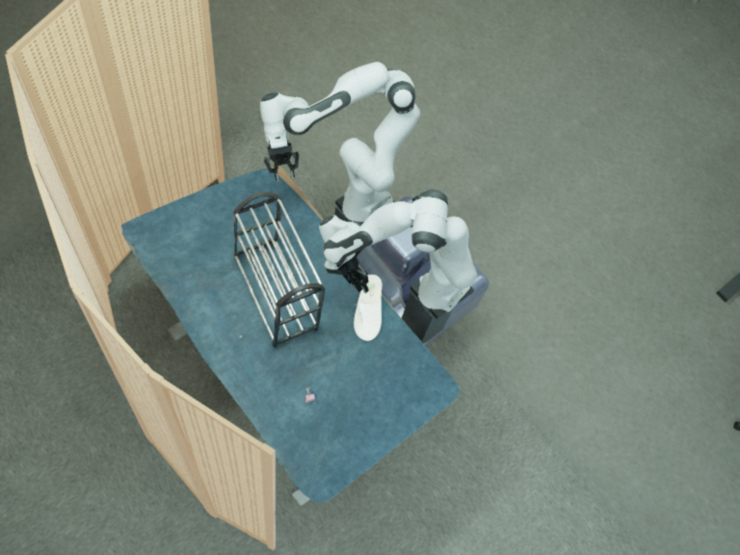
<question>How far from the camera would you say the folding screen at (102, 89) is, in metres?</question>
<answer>3.15 meters</answer>
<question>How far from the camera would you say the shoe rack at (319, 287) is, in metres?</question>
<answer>2.95 meters</answer>
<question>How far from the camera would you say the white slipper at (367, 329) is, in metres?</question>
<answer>3.31 meters</answer>
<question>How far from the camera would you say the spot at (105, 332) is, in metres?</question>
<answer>2.41 meters</answer>
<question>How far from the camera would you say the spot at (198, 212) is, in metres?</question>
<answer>3.47 meters</answer>
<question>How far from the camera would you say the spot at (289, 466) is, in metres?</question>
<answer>3.06 meters</answer>
